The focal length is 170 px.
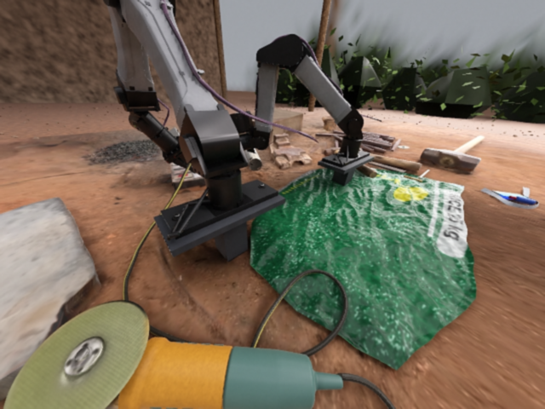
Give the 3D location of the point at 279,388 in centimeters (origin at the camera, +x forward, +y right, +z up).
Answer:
(18.3, 0.8, -19.8)

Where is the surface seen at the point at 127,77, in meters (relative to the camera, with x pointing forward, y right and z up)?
(0.391, -0.337, 0.295)

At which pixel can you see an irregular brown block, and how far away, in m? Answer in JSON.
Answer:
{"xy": [287, 156], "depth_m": 0.832}

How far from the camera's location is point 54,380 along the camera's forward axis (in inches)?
6.17

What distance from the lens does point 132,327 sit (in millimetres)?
191

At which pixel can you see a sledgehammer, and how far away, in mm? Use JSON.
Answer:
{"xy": [457, 155], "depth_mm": 656}

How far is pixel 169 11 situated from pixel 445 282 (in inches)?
25.73

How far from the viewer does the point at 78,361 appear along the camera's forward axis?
164mm

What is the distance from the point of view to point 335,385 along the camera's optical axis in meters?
0.200

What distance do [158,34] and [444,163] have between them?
3.208 feet

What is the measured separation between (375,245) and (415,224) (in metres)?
0.144

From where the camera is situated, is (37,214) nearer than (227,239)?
No

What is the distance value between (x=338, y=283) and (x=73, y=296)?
0.432m

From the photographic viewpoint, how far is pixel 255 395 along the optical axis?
0.179 m

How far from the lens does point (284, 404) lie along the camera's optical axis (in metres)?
0.180

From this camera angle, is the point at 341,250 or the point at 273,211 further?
the point at 273,211

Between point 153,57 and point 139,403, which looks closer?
point 139,403

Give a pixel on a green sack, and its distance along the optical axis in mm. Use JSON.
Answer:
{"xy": [395, 310], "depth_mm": 276}

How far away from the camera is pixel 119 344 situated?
0.179 metres

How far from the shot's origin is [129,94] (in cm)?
41.9
